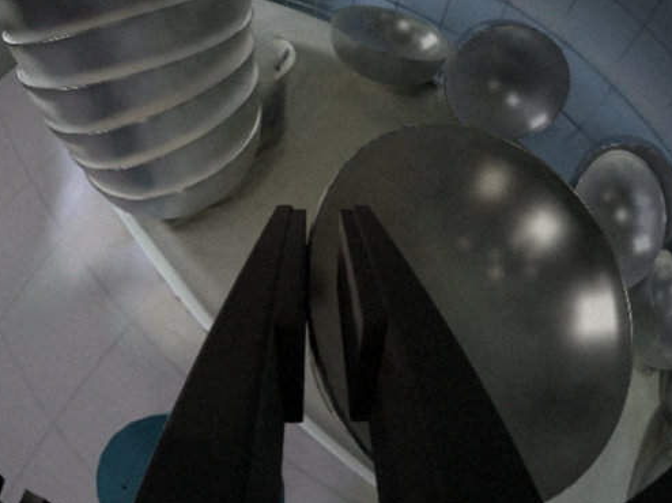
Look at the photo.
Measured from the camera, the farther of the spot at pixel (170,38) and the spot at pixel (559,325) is the spot at pixel (559,325).
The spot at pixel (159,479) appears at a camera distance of 1.6 centimetres.
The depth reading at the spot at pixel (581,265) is 9.8 centimetres.
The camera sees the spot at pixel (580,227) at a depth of 9.8 centimetres.
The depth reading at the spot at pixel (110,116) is 8.7 centimetres.
